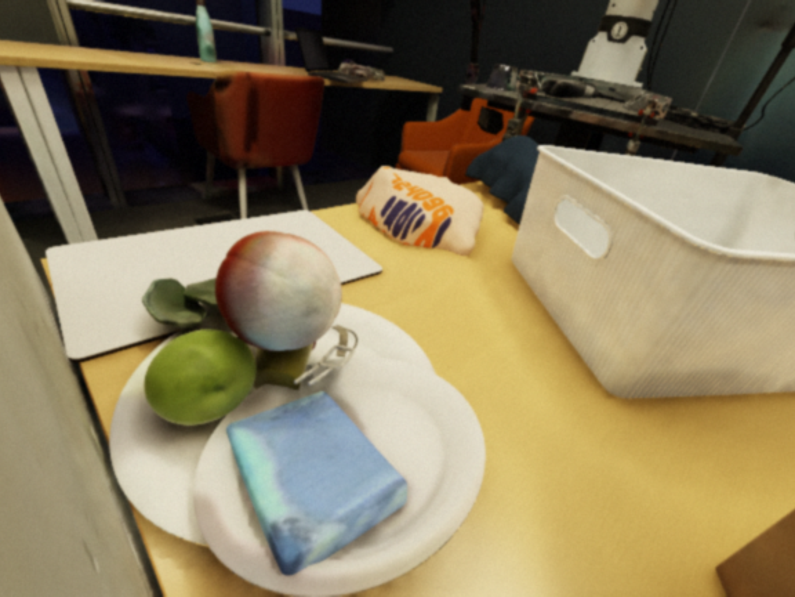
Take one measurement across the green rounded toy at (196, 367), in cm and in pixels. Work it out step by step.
Actual size ≈ 5.9 cm
Opposite edges: (185, 334), (214, 420)
Apparent size = √((214 − 185)² + (420 − 334)²) = 91 px
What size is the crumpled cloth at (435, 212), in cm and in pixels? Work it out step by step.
Actual size ≈ 21.4 cm
Opposite edges: (356, 197), (480, 221)
Apparent size = √((480 − 356)² + (221 − 197)²) = 126 px
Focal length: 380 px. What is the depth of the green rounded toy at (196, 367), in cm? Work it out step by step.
Depth = focal length × actual size ÷ apparent size = 380 × 5.9 ÷ 91 = 24.6 cm
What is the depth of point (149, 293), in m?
0.318
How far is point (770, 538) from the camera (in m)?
0.205
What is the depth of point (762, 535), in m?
0.210
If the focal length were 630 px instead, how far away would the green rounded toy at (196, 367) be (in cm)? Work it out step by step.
Depth = focal length × actual size ÷ apparent size = 630 × 5.9 ÷ 91 = 40.8 cm
